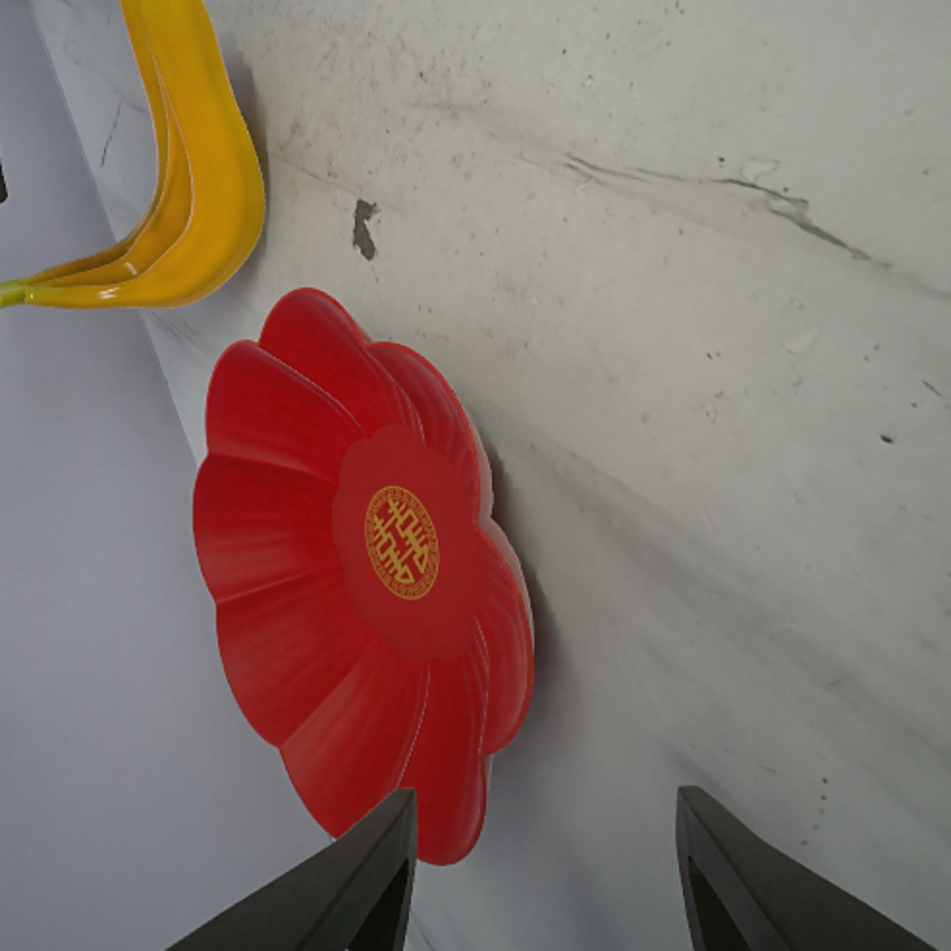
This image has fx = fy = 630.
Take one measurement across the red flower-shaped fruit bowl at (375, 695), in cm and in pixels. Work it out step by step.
Real size: about 25.0 cm
Edges: (290, 291), (434, 865)
Size in pixels = sqrt((434 - 290)^2 + (865 - 291)^2) = 592 px
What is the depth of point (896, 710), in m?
0.18
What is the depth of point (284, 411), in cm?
34.8
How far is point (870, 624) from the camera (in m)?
0.19
